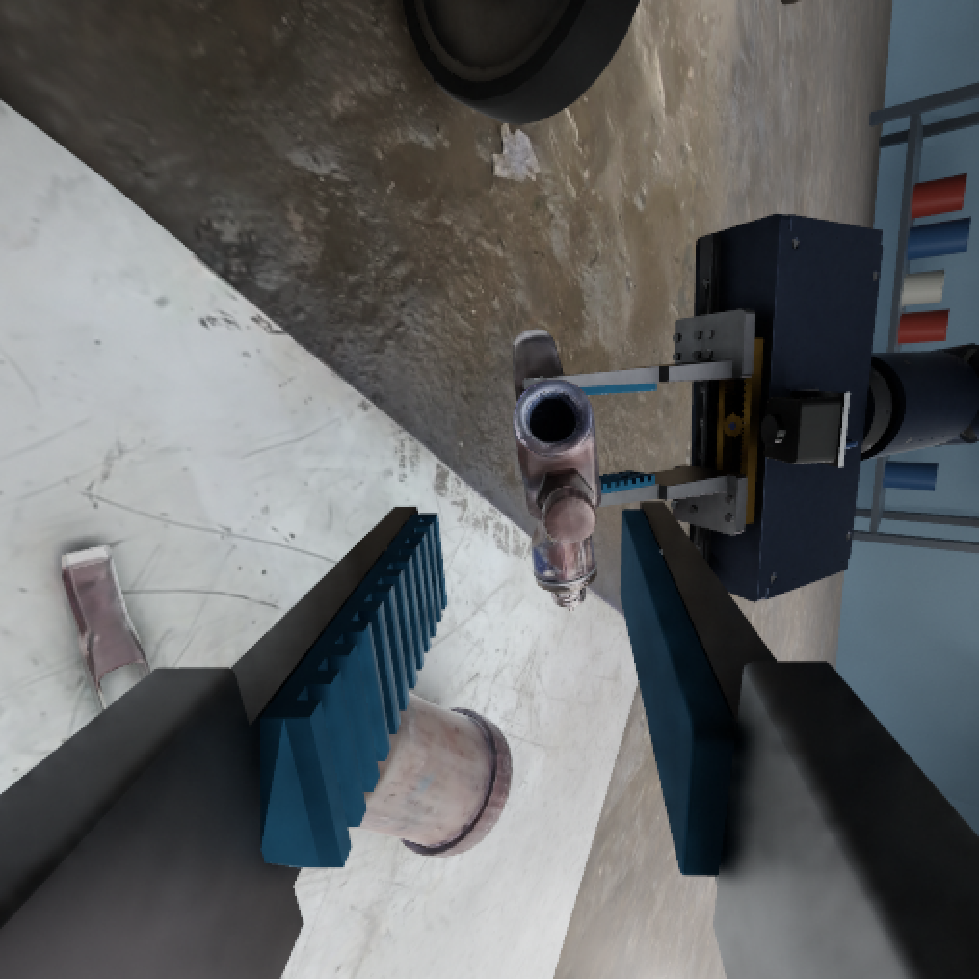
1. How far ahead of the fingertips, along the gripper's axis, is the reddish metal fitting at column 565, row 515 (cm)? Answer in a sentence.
Projected onto the approach axis, the distance from the fingertips to the reddish metal fitting at column 565, row 515 comes to 3.0 cm.
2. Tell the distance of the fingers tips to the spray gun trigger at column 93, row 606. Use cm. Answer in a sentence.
Measured at the fingertips, my distance to the spray gun trigger at column 93, row 606 is 25.9 cm.
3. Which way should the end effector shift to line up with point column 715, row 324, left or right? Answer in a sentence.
Relative to the end effector, point column 715, row 324 falls on the right.
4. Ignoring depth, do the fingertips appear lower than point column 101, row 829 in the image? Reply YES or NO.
NO.
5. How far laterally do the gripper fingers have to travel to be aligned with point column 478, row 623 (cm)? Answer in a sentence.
With respect to the gripper tips, the lateral displacement of point column 478, row 623 is 6.5 cm to the left.
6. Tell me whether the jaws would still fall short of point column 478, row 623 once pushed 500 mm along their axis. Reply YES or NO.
NO
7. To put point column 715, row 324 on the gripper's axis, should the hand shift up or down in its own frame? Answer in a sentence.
For pointing at point column 715, row 324, the required vertical shift in the gripper frame is up.
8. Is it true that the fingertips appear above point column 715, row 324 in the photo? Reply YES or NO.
NO.
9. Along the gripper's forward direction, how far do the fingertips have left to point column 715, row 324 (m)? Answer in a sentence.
Only counting the approach direction, point column 715, row 324 is forward of the fingertip plane by 0.157 m.
